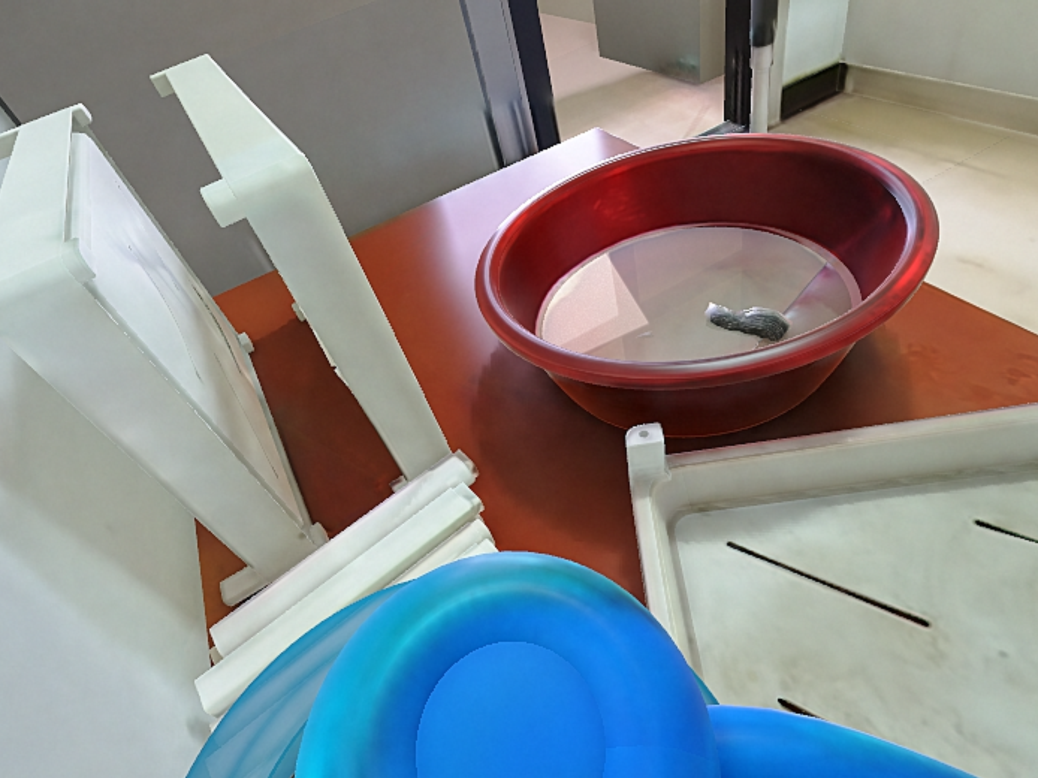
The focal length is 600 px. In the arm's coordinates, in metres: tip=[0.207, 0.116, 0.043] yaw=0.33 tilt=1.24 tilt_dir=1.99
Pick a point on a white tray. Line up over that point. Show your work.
White tray: pixel (253, 168)
Where the gripper would land: (516, 732)
Gap right in the image ≈ -0.162 m
Gap up in the image ≈ 0.301 m
Image right, in the arm's axes = (cos(yaw), sin(yaw)) = (cos(0.33), sin(0.33)) = (0.946, 0.324)
Image up, in the arm's axes = (-sin(yaw), cos(yaw)) = (-0.324, 0.946)
Move = gap right × image right + gap up × image up = -0.162 × (0.946, 0.324) + 0.301 × (-0.324, 0.946) = (-0.251, 0.232) m
New position = tip + move = (0.207, 0.116) + (-0.251, 0.232) = (-0.044, 0.348) m
Length of the move = √((-0.251)² + 0.232²) = 0.342 m
Lined up already (within 0.02 m)? 0.342 ≥ 0.02, so no
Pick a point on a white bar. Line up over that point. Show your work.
White bar: pixel (386, 512)
Where the gripper would land: (516, 732)
Gap right in the image ≈ -0.177 m
Gap up in the image ≈ 0.243 m
Image right, in the arm's axes = (cos(yaw), sin(yaw)) = (cos(0.33), sin(0.33)) = (0.946, 0.324)
Image up, in the arm's axes = (-sin(yaw), cos(yaw)) = (-0.324, 0.946)
Move = gap right × image right + gap up × image up = -0.177 × (0.946, 0.324) + 0.243 × (-0.324, 0.946) = (-0.246, 0.173) m
New position = tip + move = (0.207, 0.116) + (-0.246, 0.173) = (-0.039, 0.289) m
Length of the move = √((-0.246)² + 0.173²) = 0.301 m
Lined up already (within 0.02 m)? 0.301 ≥ 0.02, so no
